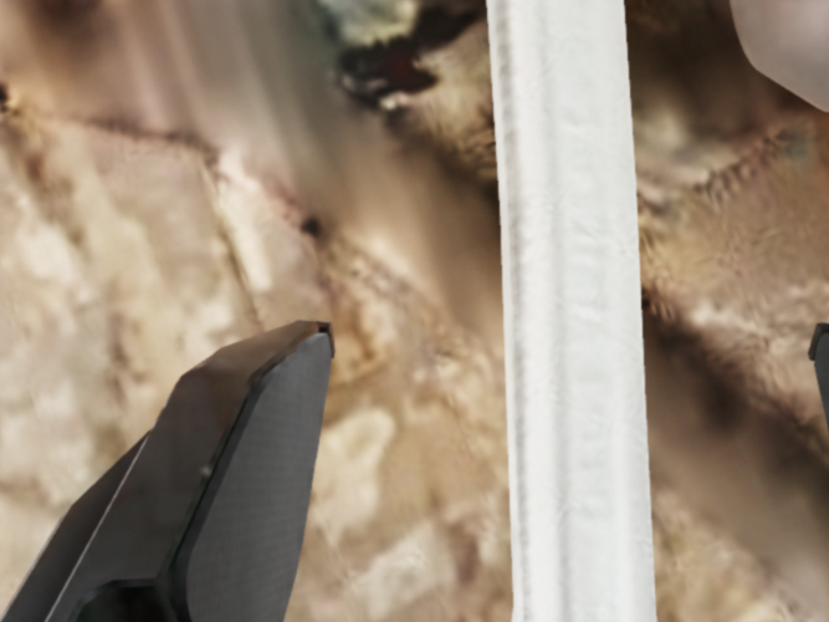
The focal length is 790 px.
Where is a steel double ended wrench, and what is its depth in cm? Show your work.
Location: (549, 229)
Opposite edges: (504, 357), (643, 354)
Span in pixels = √((643 - 504)² + (357 - 354)²) = 139 px
Actual span ≈ 2.1 cm
Depth = focal length · actual span / span in pixels = 790 · 2.1 / 139 = 11.9 cm
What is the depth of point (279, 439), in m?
0.08
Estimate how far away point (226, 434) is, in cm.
7.2
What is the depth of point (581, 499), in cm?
11.9
